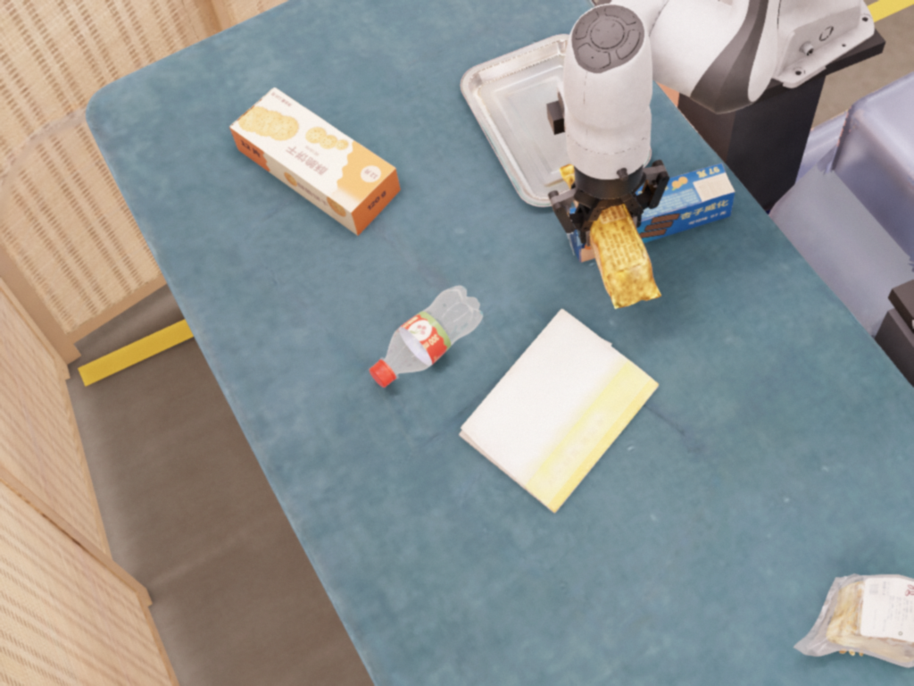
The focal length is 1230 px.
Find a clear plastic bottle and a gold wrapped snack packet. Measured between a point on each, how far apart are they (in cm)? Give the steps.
Clear plastic bottle: at (403, 353), depth ≈ 144.2 cm
Gold wrapped snack packet: at (631, 286), depth ≈ 139.4 cm
Difference across the image ≈ 27.2 cm
Depth difference = 144.2 - 139.4 = 4.8 cm
Distance = √(difference across the image² + depth difference²) = √(27.2² + 4.8²) = 27.6 cm
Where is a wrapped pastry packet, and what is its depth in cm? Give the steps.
Location: (860, 616)
Edge pixels: (853, 655), (863, 575)
Size in pixels = √((863 - 853)² + (655 - 575)²) = 81 px
Real size ≈ 8.8 cm
Distance from the camera = focal length × real size / size in pixels = 1230 × 8.8 / 81 = 133.6 cm
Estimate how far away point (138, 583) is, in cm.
212.4
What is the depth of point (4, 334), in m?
1.988
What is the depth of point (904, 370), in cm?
150.0
